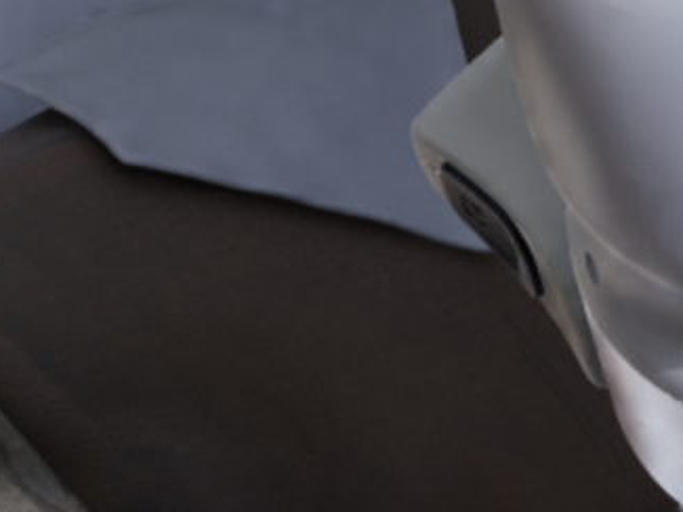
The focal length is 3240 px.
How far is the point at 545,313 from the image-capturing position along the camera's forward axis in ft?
4.977

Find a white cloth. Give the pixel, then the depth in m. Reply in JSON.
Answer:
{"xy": [261, 66], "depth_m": 1.514}

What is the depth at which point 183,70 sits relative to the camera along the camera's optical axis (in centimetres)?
149.9

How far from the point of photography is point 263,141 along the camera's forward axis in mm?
1460

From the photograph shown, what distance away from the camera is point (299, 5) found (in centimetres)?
159.0

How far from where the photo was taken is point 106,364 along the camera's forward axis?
1.327 m

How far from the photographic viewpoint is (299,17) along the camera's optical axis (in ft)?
5.167

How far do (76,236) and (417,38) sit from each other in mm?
299

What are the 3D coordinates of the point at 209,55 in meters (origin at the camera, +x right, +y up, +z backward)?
(-0.061, 0.093, -1.514)

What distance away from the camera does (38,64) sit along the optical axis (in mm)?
1532

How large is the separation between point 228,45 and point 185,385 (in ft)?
0.800

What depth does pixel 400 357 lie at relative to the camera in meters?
1.416

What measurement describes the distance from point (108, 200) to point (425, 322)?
0.155 m

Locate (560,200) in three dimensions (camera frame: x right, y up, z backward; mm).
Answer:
(38, 10, -567)
